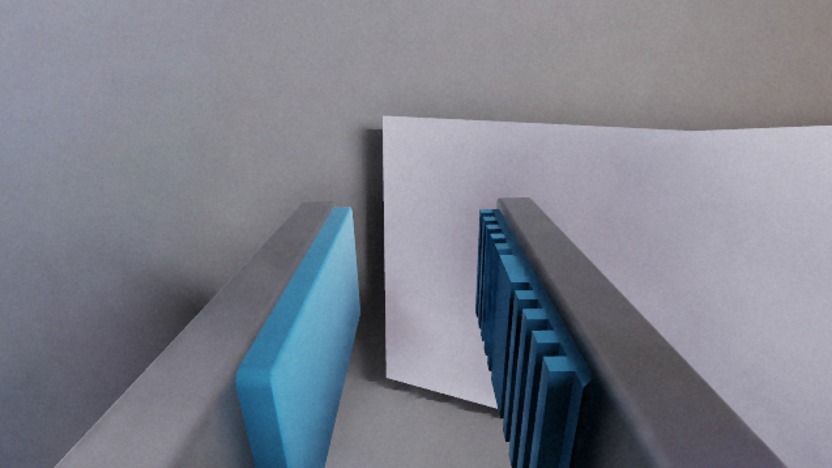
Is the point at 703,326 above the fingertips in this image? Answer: No.
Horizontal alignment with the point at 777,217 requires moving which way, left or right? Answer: Hmm, right.
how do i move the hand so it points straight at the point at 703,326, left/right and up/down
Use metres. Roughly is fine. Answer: Go 0.06 m right and 0.02 m down.
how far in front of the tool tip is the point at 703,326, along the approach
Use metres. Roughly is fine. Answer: I'd say 0.01 m.
